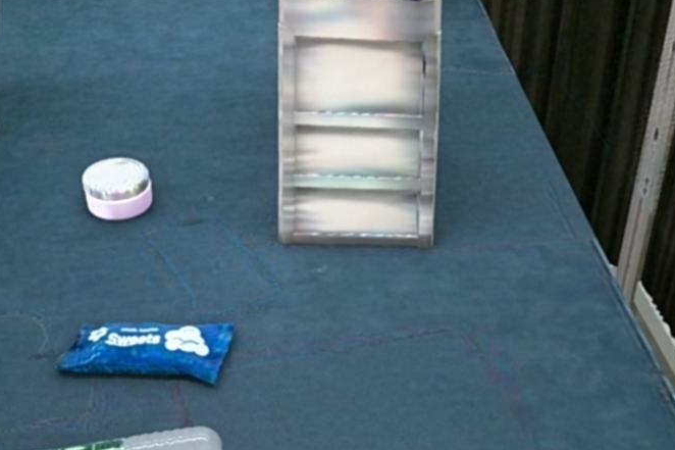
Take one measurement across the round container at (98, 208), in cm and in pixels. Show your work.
Real span: about 5.8 cm
Edges: (89, 209), (151, 197)
Apparent span = sqrt((151 - 89)^2 + (209 - 197)^2) = 63 px
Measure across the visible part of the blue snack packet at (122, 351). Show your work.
Real span: about 12.5 cm
Edges: (66, 351), (225, 353)
Apparent span = sqrt((225 - 66)^2 + (353 - 351)^2) = 159 px
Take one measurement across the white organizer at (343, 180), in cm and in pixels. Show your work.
Real span: about 13.0 cm
Edges: (278, 70), (440, 70)
Apparent span = 440 - 278 = 162 px
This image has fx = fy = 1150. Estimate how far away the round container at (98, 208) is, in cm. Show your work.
Distance = focal length * real span / apparent span = 1150 * 5.8 / 63 = 105.9 cm
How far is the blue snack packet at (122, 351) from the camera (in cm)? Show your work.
Distance = focal length * real span / apparent span = 1150 * 12.5 / 159 = 90.4 cm
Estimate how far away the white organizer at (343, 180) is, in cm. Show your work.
Distance = focal length * real span / apparent span = 1150 * 13.0 / 162 = 92.3 cm
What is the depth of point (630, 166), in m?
1.901
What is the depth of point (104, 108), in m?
1.222
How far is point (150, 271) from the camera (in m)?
0.992
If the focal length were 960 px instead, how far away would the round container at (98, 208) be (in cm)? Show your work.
Distance = focal length * real span / apparent span = 960 * 5.8 / 63 = 88.4 cm
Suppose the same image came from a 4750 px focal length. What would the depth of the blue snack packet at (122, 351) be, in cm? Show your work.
Distance = focal length * real span / apparent span = 4750 * 12.5 / 159 = 373.4 cm
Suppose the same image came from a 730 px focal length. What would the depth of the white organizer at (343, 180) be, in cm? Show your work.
Distance = focal length * real span / apparent span = 730 * 13.0 / 162 = 58.6 cm
